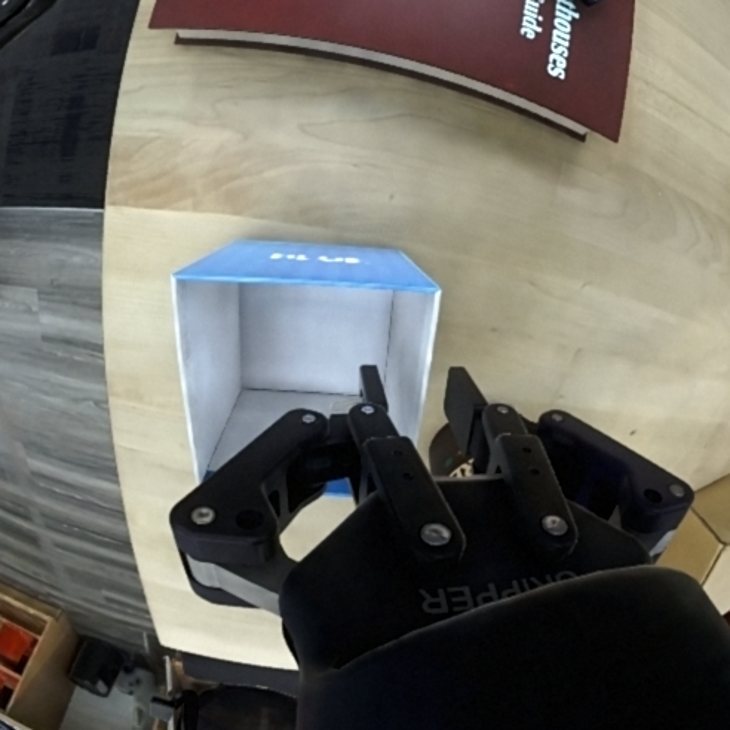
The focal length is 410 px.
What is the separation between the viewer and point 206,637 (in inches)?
14.32

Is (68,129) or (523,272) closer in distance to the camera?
(523,272)

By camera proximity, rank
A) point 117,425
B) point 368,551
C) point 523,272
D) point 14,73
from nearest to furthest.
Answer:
point 368,551
point 523,272
point 117,425
point 14,73

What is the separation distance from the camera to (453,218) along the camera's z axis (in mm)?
210

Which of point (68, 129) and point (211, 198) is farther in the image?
point (68, 129)

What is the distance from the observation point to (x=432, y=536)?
0.230ft

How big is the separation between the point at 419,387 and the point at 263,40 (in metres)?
0.19

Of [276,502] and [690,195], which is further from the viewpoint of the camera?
[690,195]

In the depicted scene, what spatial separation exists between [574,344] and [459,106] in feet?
0.54

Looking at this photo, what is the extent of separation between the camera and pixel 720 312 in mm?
245

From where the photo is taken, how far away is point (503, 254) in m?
0.22

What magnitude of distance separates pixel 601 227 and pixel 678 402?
0.583 feet

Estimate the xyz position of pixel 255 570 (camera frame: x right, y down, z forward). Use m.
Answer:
(-0.022, 0.043, 0.074)

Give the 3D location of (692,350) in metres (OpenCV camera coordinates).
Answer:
(0.267, -0.009, 0.256)

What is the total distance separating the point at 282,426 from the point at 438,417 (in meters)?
0.16

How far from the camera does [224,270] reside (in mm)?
131

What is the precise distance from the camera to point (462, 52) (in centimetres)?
14.3

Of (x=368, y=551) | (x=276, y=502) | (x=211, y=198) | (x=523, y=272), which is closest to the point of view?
(x=368, y=551)

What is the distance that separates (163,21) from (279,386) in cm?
21.2

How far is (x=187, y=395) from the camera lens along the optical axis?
14.0 cm

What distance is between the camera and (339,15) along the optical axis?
13.3 centimetres

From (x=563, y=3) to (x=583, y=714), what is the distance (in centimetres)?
25.1

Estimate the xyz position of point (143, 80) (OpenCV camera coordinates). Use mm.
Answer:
(-122, -159, 164)
